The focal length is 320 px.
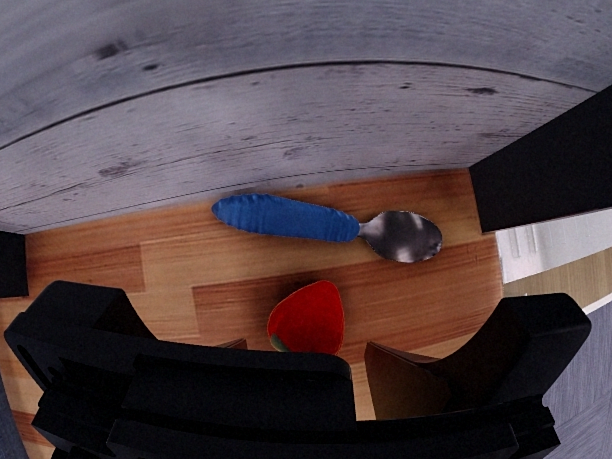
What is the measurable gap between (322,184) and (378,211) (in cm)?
3.8

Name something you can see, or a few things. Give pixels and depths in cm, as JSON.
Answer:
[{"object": "red strawberry", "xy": [294, 320], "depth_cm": 14.8}, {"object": "spoon", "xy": [406, 235], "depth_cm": 19.0}]

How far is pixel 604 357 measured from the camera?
2.666ft

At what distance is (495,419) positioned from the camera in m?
0.036

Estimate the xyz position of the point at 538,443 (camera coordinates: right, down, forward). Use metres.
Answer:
(0.034, 0.031, 0.030)

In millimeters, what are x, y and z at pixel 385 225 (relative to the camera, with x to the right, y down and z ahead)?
(48, -2, 190)

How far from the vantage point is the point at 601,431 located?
30.62 inches

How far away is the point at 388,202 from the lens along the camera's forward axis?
194mm

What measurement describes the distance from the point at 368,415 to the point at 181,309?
134 millimetres

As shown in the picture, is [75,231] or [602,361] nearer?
[75,231]

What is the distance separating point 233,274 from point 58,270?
0.129m

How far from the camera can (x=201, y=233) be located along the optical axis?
0.185 metres

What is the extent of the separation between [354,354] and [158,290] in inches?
4.92

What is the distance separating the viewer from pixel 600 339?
81.9cm

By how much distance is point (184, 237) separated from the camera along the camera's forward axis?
0.184 metres

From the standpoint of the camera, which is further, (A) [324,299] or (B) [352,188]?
(B) [352,188]

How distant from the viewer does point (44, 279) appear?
0.173m

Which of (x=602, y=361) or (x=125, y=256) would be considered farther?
(x=602, y=361)
